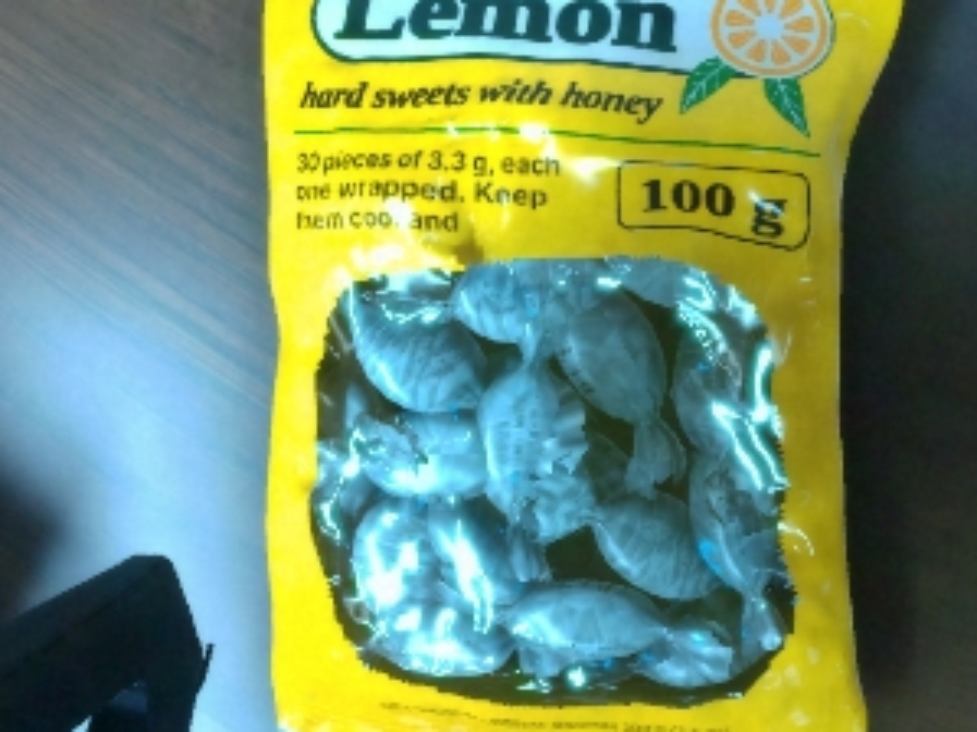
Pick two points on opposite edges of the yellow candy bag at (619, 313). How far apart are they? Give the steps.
Physical size ≈ 9.1 cm
Endpoints: (274, 294), (839, 326)
Apparent size = √((839 - 274)² + (326 - 294)²) = 566 px
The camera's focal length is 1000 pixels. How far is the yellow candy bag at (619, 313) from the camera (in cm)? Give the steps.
Depth = focal length · physical size / apparent size = 1000 · 9.1 / 566 = 16.1 cm
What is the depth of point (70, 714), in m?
0.07
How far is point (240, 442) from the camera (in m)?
0.18
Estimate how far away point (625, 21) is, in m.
0.16
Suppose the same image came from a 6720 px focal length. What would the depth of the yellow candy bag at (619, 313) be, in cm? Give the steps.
Depth = focal length · physical size / apparent size = 6720 · 9.1 / 566 = 108.0 cm
